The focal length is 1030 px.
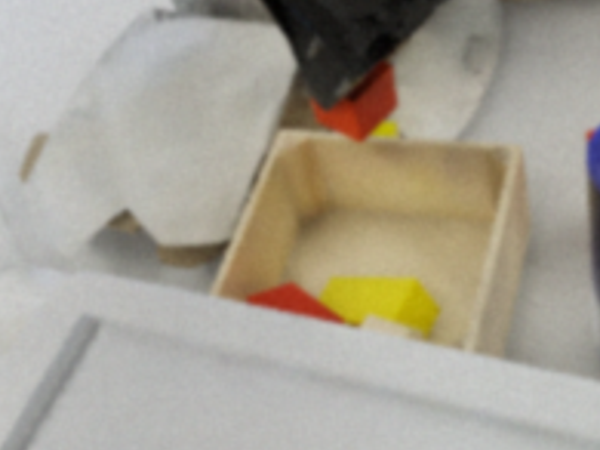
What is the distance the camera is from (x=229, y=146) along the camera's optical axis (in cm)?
55.5

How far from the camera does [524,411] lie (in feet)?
1.19

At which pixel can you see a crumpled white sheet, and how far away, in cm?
[173, 90], 56.5 cm

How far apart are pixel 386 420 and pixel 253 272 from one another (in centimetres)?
17.4

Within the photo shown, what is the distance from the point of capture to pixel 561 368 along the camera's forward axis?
1.643 ft

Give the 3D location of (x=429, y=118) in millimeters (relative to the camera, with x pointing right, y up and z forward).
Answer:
(78, 64, 622)

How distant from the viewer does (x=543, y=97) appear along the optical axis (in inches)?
24.25

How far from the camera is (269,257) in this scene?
1.817ft

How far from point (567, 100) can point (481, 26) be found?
8.6 cm

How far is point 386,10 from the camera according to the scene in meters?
0.40

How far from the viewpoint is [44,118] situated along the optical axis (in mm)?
714

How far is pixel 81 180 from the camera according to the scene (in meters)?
0.57

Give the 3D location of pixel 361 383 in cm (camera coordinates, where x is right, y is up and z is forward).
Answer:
(2.3, -5.8, 38.5)

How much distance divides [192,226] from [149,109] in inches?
2.90
